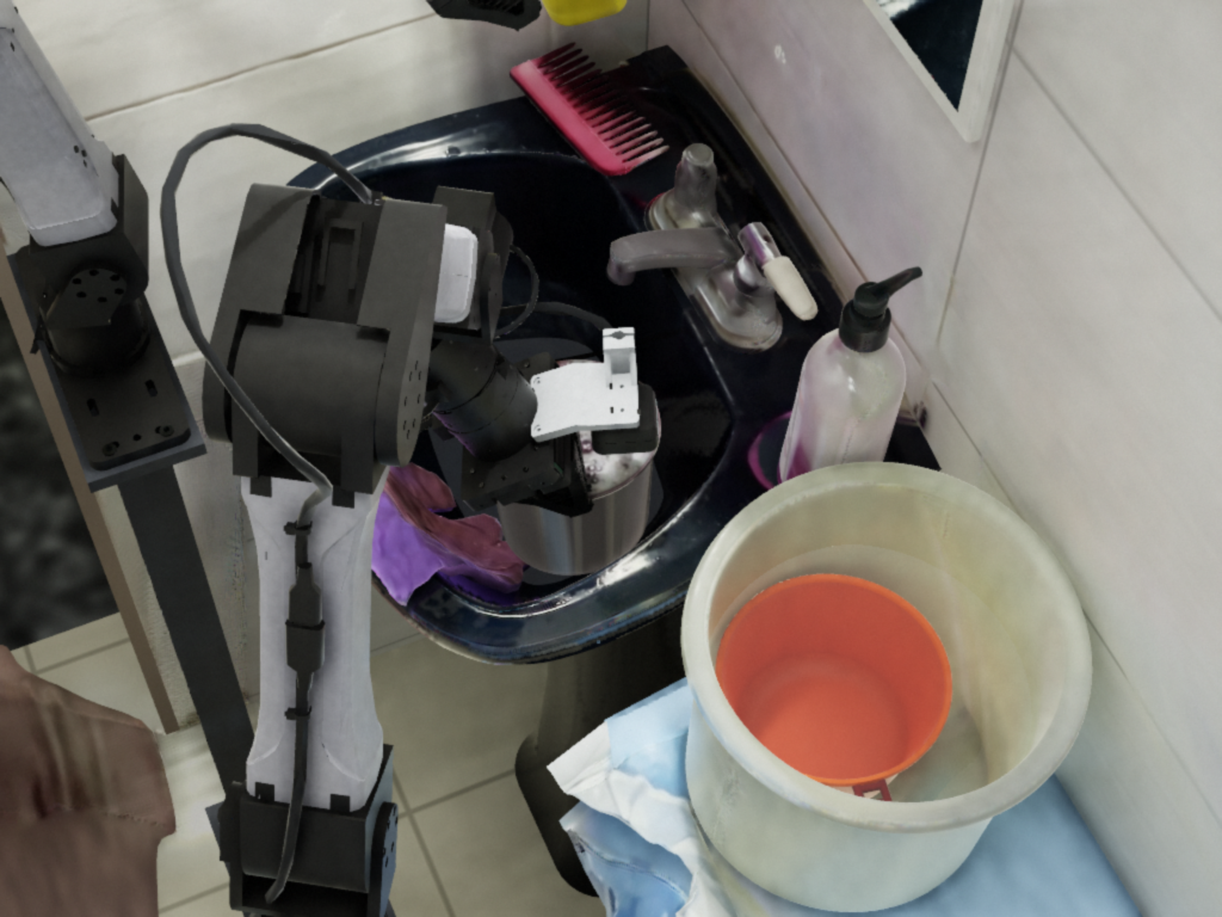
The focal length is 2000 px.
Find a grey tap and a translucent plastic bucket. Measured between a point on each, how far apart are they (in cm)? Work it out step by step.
Grey tap: at (747, 313), depth ≈ 138.7 cm
Translucent plastic bucket: at (926, 658), depth ≈ 125.4 cm
Gap across the image ≈ 24.8 cm
Depth gap = 138.7 − 125.4 = 13.3 cm
Total distance = √(gap across the image² + depth gap²) = √(24.8² + 13.3²) = 28.1 cm
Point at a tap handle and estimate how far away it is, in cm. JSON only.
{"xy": [788, 288], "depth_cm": 132.5}
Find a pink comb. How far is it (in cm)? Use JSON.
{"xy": [585, 139], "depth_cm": 149.9}
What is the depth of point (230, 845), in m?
1.053
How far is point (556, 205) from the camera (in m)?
1.531
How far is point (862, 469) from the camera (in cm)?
125.3
